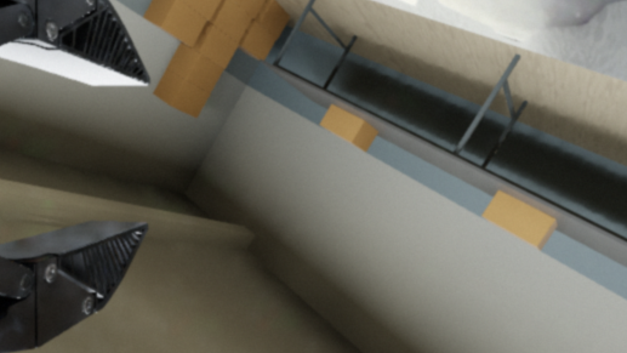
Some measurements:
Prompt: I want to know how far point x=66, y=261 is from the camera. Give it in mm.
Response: Point x=66, y=261 sits about 131mm away.

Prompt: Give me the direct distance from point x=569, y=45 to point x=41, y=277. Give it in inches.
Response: Close to 40.7in.

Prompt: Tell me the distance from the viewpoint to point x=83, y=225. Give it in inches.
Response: It's about 6.9in away.

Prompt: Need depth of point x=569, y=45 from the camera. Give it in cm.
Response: About 91.4cm from the camera.

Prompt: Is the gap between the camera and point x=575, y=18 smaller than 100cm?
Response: Yep

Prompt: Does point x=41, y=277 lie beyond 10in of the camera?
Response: Nope

